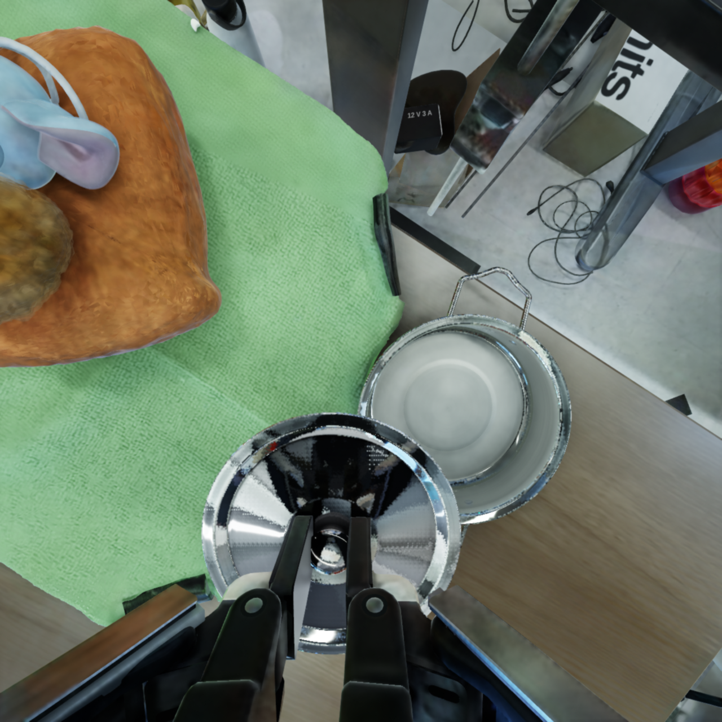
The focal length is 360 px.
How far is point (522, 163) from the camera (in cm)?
84.8
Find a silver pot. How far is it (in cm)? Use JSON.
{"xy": [522, 412], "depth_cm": 19.5}
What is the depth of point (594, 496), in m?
0.202
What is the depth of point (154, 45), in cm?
17.2
